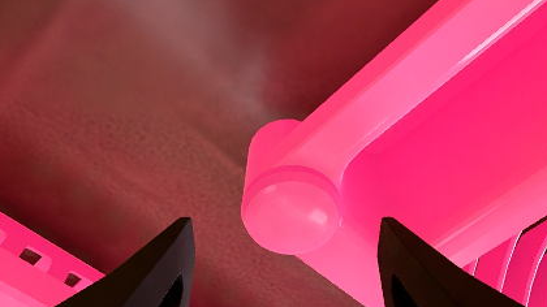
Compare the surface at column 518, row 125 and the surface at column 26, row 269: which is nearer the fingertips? Nearer: the surface at column 518, row 125
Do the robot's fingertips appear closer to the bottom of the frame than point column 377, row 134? Yes
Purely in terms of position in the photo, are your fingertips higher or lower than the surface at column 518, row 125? Lower
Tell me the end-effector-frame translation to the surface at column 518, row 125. 7.6 cm right, 1.6 cm up and 3.4 cm forward
